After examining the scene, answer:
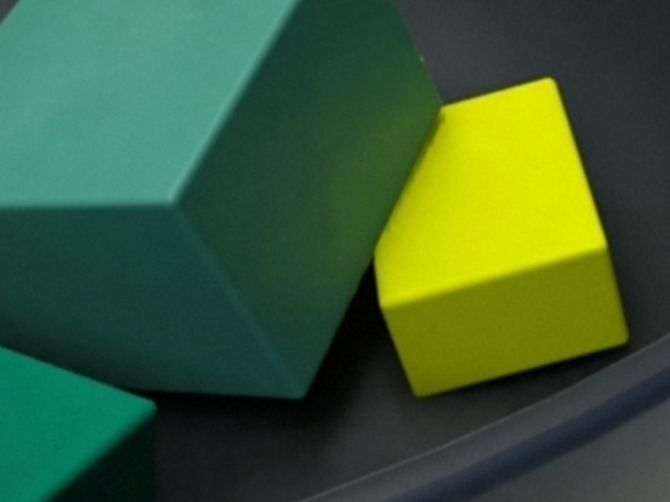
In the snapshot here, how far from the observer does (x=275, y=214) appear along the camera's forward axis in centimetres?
12.4

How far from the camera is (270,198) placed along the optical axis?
12.3 centimetres

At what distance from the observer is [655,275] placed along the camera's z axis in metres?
0.14

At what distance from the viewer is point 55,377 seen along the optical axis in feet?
0.38

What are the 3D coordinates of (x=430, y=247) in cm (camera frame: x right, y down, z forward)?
(0.9, 0.0, 13.6)

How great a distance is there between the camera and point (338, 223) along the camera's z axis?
0.13 metres

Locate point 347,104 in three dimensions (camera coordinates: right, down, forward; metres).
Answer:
(0.001, -0.014, 0.133)

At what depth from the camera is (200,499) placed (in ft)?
0.44

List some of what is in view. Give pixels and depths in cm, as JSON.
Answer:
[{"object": "large green block", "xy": [142, 110], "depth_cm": 12.3}, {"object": "yellow block", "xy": [474, 207], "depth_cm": 13.8}]

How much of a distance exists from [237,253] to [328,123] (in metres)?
0.02

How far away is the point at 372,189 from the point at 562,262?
0.78 inches

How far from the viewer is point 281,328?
0.409 feet

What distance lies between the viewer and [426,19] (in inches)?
7.25

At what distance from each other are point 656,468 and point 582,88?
0.11 meters
